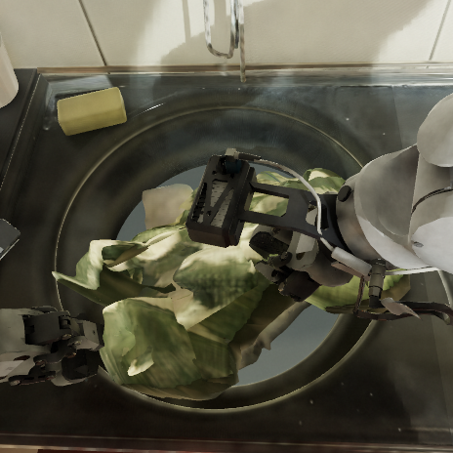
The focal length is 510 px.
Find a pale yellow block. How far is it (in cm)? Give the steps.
Pixel: (71, 122)
Edge pixels: (58, 119), (123, 103)
Size in the image = √((123 − 58)² + (119 − 103)²) = 67 px
Actual size ≈ 9.2 cm
Distance = focal length × actual size ÷ size in the image = 510 × 9.2 ÷ 67 = 70.0 cm
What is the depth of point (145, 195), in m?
0.809
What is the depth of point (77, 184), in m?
0.722
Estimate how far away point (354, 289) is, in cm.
51.8
